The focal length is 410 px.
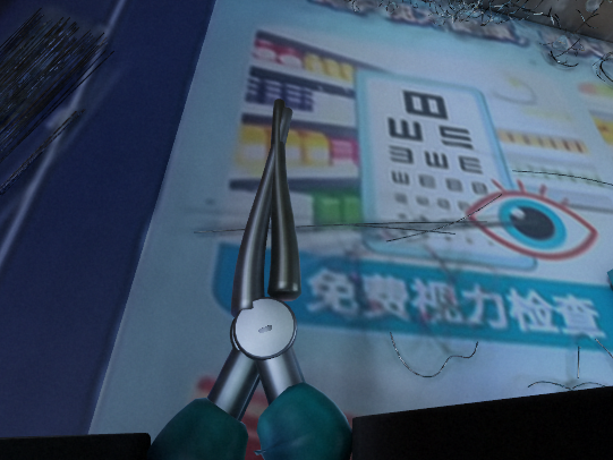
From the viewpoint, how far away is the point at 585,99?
1.133ft

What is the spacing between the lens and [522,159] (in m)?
0.29

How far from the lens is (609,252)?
9.89 inches

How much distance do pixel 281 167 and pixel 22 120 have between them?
0.21m

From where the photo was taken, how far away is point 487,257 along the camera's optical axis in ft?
0.77

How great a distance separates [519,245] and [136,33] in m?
0.29

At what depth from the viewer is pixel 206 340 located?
0.603 feet

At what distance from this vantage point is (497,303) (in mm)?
218

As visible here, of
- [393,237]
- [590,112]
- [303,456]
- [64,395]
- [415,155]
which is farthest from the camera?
[590,112]

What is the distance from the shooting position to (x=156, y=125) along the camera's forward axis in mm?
254

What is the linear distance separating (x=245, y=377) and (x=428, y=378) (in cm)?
13.2

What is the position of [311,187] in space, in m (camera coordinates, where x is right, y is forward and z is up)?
(0.003, 0.244, 0.025)

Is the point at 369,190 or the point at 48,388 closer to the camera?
the point at 48,388

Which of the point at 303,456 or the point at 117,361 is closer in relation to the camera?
the point at 303,456

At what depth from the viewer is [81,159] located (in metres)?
0.23

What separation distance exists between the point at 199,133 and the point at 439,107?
175 mm

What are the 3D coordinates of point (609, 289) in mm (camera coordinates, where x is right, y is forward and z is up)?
(176, 235, -35)
